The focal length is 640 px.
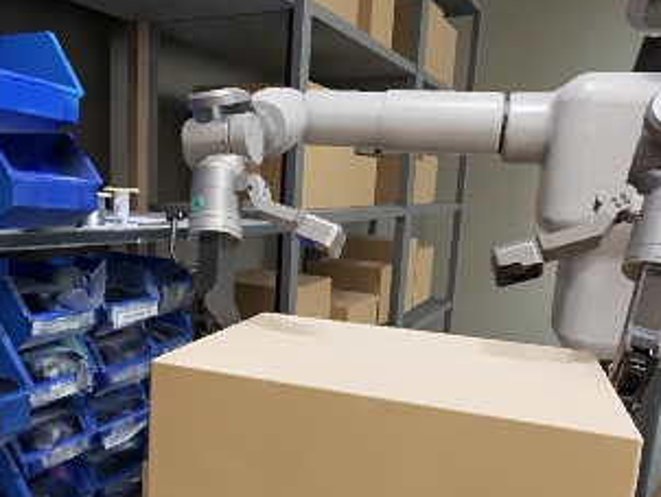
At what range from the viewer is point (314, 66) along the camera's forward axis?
209.5cm

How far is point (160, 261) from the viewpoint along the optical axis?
46.64 inches

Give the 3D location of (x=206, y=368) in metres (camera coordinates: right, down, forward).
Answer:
(-0.096, 0.094, 0.479)

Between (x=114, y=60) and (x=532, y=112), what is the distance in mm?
1156

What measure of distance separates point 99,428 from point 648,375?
76.3 cm

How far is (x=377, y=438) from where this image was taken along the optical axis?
44.6cm

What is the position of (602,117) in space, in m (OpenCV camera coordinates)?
(0.341, -0.163, 0.865)

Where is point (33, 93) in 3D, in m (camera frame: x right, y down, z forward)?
(-0.367, -0.190, 0.764)

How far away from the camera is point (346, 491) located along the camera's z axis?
453mm

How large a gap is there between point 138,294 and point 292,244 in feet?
1.588

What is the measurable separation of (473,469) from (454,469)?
13 millimetres

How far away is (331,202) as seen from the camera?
1836 millimetres

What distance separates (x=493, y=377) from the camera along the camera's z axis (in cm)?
52.4

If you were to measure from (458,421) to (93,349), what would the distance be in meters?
0.676

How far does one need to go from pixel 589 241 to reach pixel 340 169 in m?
1.311

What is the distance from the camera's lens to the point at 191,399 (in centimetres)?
48.2

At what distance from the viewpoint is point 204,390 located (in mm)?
479

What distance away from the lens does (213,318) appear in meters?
0.616
